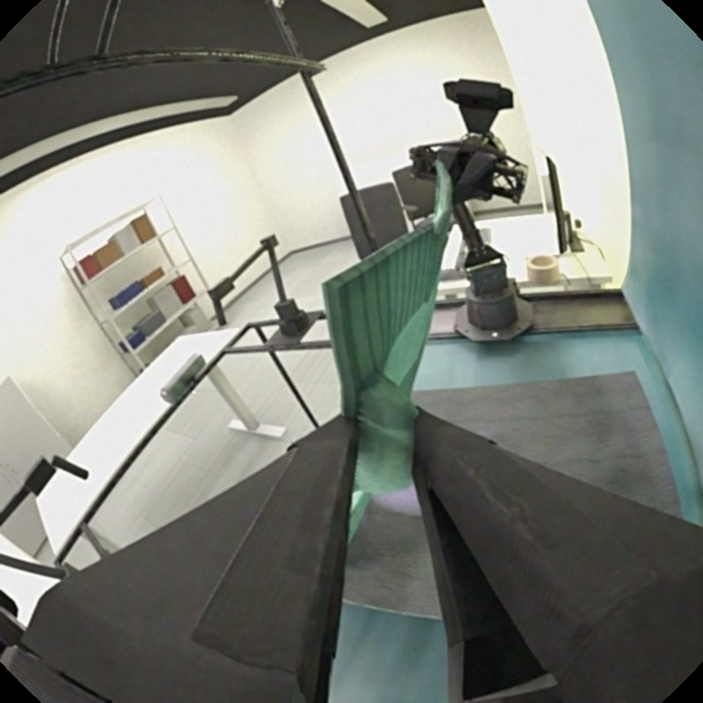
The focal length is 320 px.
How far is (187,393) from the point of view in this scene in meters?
1.064

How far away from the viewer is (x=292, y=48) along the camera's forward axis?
0.567 m

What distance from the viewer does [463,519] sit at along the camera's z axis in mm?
44

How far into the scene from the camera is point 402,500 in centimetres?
39.5

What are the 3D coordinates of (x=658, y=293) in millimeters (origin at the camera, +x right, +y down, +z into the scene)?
(648, -123, 454)

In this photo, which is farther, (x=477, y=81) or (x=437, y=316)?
(x=437, y=316)

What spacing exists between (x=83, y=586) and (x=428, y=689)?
0.471m

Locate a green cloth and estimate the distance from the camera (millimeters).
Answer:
(403, 301), 101 millimeters

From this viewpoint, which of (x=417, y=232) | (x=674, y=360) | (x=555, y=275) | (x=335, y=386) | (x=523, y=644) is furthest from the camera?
(x=335, y=386)

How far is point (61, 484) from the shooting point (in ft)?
3.097

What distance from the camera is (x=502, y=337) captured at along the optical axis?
2.219ft

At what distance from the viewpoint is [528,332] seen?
682mm

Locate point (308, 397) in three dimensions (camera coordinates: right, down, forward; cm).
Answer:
(-27.3, 29.7, 204.8)

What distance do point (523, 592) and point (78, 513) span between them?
4.475 ft

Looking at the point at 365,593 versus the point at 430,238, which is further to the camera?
the point at 365,593

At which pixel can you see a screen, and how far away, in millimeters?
(564, 226), 786 millimeters

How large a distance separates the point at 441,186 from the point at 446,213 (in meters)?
0.114

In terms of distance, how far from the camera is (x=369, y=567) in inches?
13.01

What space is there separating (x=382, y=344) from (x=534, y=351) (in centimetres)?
69.7
